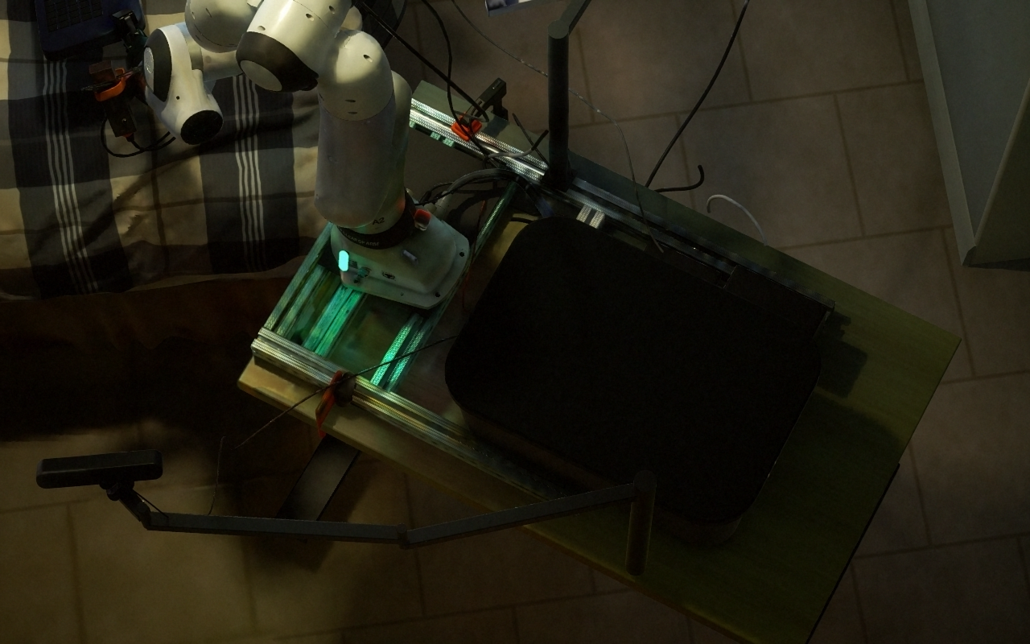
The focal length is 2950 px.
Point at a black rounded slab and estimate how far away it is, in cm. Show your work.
Position in the image: (617, 344)
Opposite edges: (478, 298), (781, 452)
Size in the image = √((781 − 478)² + (452 − 298)²) = 340 px
True size ≈ 51.8 cm
Depth = focal length × true size / size in the image = 2950 × 51.8 / 340 = 449.4 cm
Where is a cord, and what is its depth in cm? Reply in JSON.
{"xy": [489, 174], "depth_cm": 470.7}
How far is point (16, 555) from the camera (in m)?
5.327
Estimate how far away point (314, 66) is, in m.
4.110
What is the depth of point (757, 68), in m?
5.696
